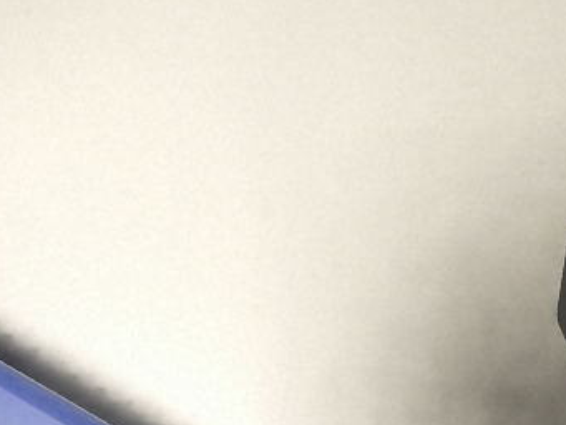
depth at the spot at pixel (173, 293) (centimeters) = 35.3
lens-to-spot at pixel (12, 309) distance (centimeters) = 35.2
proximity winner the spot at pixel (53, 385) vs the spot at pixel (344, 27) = spot at pixel (53, 385)
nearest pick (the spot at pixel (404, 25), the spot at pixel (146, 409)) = spot at pixel (146, 409)
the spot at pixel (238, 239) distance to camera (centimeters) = 36.0
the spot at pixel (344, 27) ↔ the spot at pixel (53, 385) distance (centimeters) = 19.1
